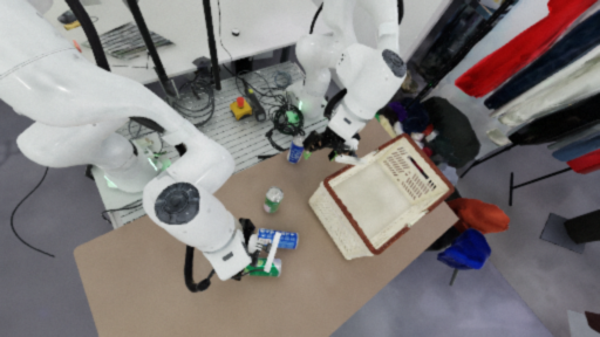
> What's the z-distance of the emergency stop button at (245,110) from the camera? Answer in a sentence.
It's roughly 1079mm from the lens.
> For the spot at (20,253) and the cream shopping basket at (353,224), how much farther from the camera is the first? Tell me briefly.
By about 692mm.
> From the camera's point of view, which is nearer: the spot at (177,203) or the spot at (144,4)? Answer in a sentence.
That's the spot at (177,203).
